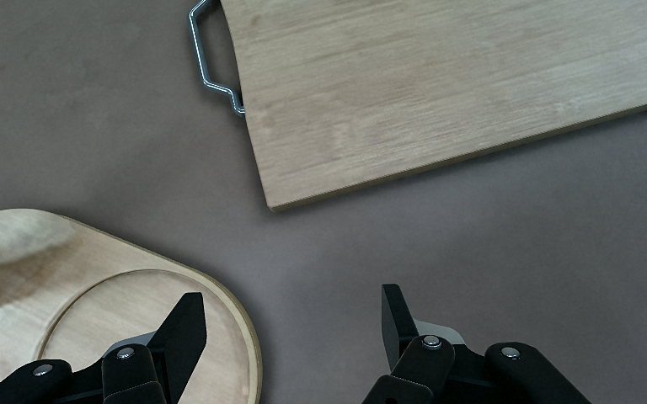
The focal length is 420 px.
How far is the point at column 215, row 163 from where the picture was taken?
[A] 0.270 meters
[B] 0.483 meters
A
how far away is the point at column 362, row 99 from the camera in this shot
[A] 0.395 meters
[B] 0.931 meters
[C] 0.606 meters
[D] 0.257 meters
D
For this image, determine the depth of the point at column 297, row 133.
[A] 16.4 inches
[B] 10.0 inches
B
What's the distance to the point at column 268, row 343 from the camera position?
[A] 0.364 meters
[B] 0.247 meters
B
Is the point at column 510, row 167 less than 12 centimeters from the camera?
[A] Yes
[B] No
B
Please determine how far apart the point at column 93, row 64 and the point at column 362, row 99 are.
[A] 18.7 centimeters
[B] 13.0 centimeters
A
